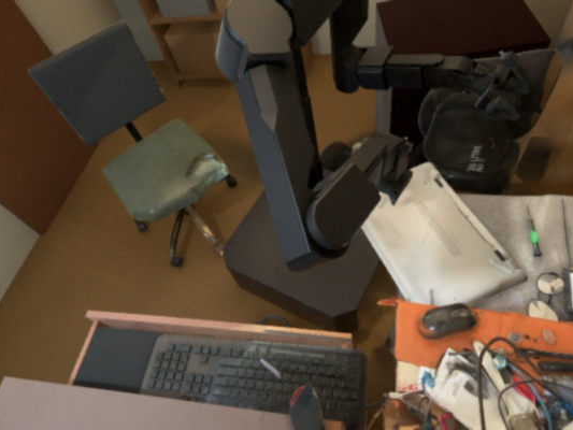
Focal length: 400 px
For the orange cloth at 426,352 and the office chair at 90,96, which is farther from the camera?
the office chair

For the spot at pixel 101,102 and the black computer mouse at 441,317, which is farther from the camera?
the spot at pixel 101,102

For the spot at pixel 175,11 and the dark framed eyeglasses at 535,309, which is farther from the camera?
the spot at pixel 175,11

